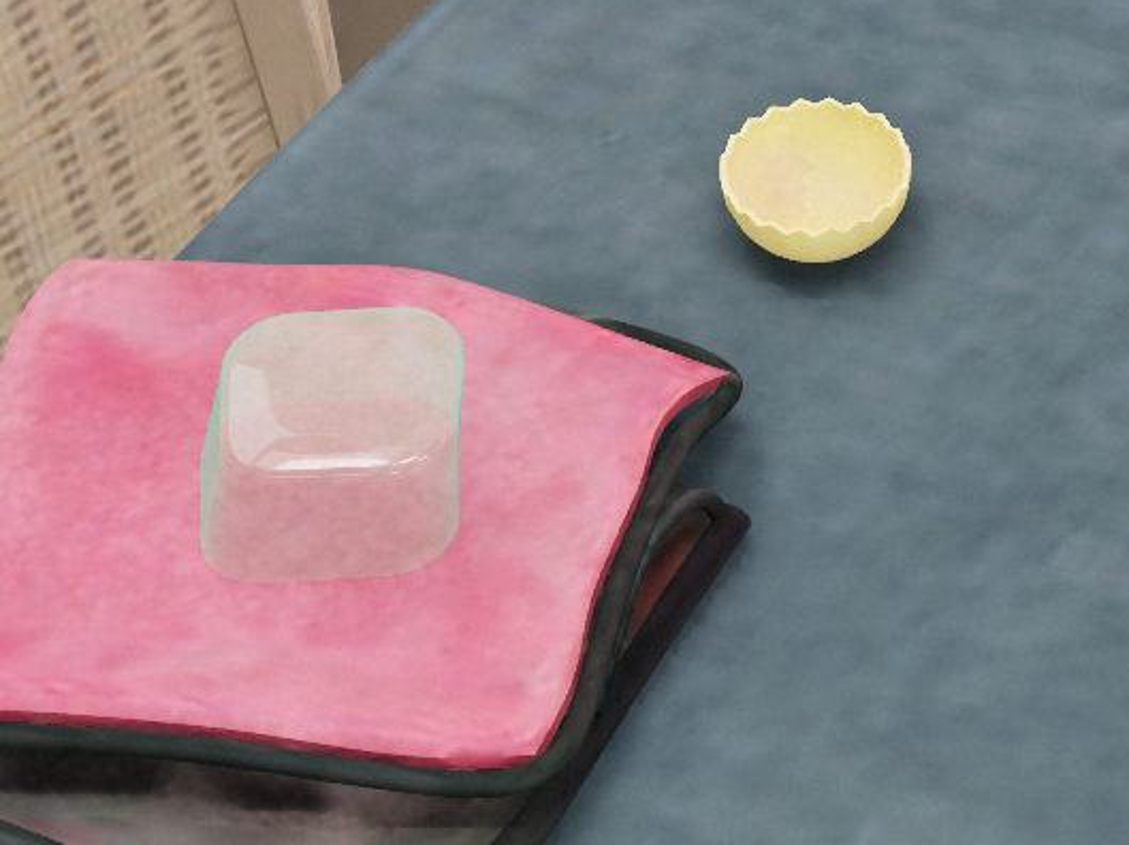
- closer: the yellow fluted cup at (824, 169) or the clear container at (319, 395): The clear container
- Euclidean distance the yellow fluted cup at (824, 169) to the clear container at (319, 395): 16.7 centimeters
- gripper opening for the yellow fluted cup at (824, 169): 4.5 centimeters
